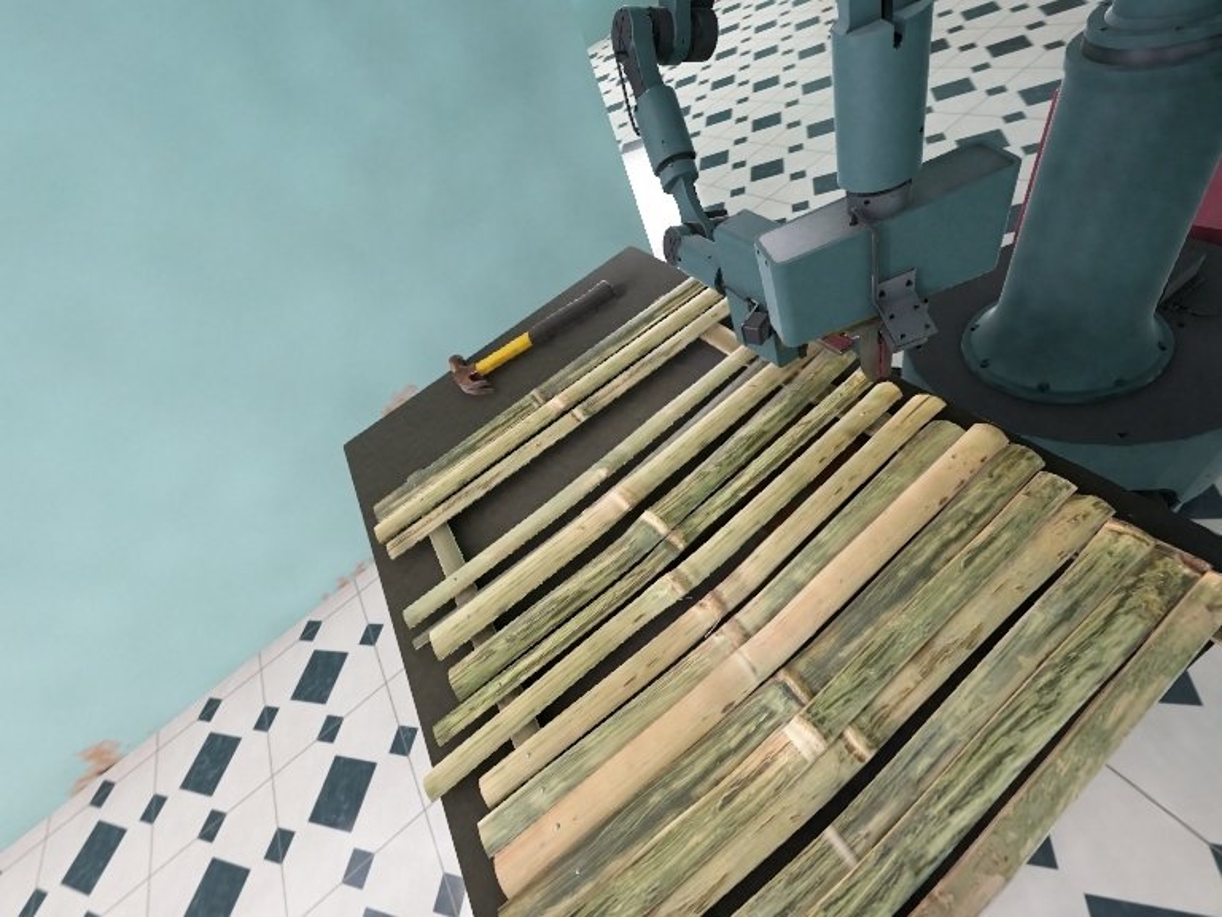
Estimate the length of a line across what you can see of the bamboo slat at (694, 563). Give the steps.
True span ≈ 60.3 cm
Endpoints: (426, 795), (898, 388)
Apparent span = sqrt((898 - 426)^2 + (795 - 388)^2) = 623 px
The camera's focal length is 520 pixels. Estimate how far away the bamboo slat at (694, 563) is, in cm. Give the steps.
Depth = focal length * true span / apparent span = 520 * 60.3 / 623 = 50.3 cm
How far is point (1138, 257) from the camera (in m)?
0.612
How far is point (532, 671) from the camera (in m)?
0.503
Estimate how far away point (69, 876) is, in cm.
117.7
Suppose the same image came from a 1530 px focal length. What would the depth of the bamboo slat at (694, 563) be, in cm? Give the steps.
Depth = focal length * true span / apparent span = 1530 * 60.3 / 623 = 148.1 cm
